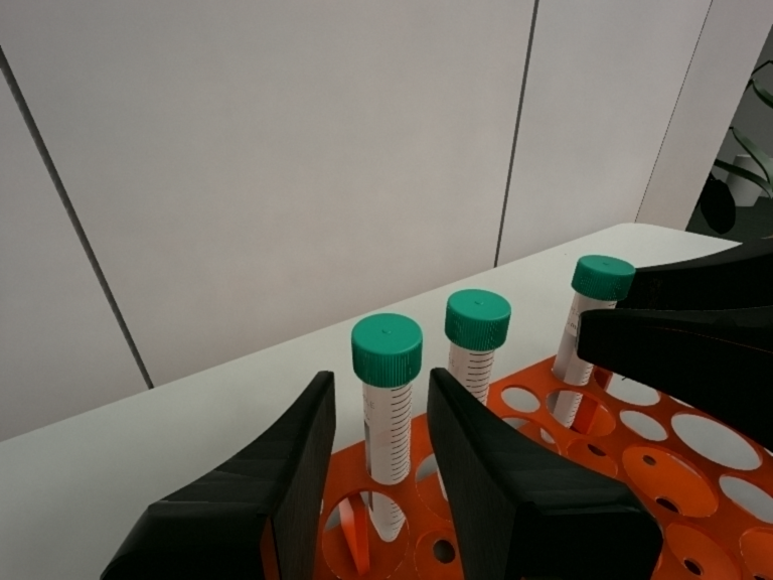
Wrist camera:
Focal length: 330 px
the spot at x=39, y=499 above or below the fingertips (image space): below
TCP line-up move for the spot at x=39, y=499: left: 18.1 centimeters / down: 8.9 centimeters
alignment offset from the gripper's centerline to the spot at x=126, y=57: left: 14.5 centimeters / up: 14.0 centimeters
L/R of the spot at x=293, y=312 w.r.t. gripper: left
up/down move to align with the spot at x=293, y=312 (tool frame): down: 5.2 centimeters
